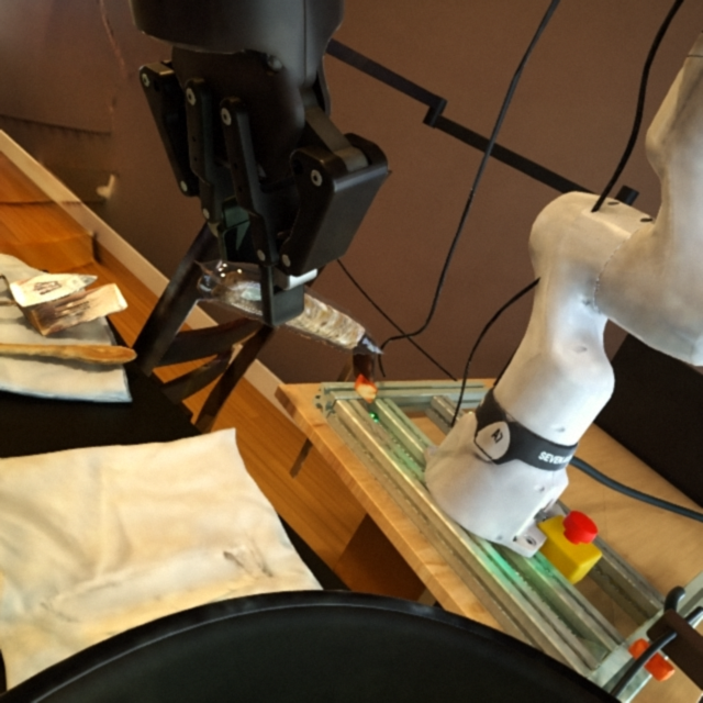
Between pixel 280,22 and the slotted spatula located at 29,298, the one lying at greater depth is the slotted spatula located at 29,298.
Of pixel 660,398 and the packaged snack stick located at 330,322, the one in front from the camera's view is the packaged snack stick located at 330,322.
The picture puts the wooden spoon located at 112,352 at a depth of 26 inches.
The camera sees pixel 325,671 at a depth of 7 inches.
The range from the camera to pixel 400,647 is 7 inches.
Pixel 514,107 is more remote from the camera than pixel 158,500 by 42 inches.
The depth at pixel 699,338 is 20 inches.
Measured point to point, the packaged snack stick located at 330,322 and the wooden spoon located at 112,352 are 17 inches apart.
